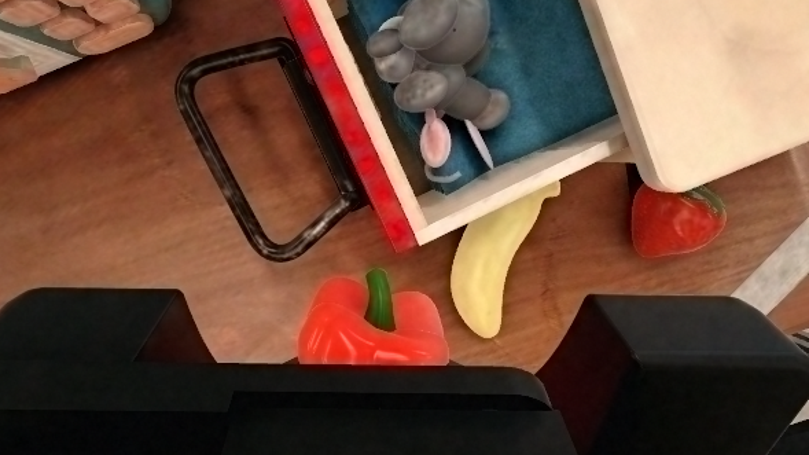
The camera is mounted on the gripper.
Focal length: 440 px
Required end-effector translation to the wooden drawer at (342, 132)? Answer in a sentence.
Seen from the gripper's frame, the fingertips reach the wooden drawer at (342, 132) by moving 9 millimeters to the left, 71 millimeters up and 40 millimeters forward.
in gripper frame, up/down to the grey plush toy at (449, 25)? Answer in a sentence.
Aligning the fingers with the grey plush toy at (449, 25), as seen in the wrist camera, takes a vertical move of 104 millimeters up.
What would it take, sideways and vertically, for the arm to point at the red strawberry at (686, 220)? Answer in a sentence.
Getting the TCP in line with the red strawberry at (686, 220) takes 152 millimeters to the right and 13 millimeters up.
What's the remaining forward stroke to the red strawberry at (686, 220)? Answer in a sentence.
In the pointing direction, the distance still to close between the jaws and the red strawberry at (686, 220) is 72 millimeters.
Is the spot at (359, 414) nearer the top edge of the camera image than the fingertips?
No.
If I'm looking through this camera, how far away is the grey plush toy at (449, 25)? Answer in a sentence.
The distance from the camera to the grey plush toy at (449, 25) is 159 millimeters.
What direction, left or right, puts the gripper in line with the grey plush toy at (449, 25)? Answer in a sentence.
Compared with the jaws, the grey plush toy at (449, 25) is off to the right.
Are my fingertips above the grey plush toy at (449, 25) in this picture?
No.
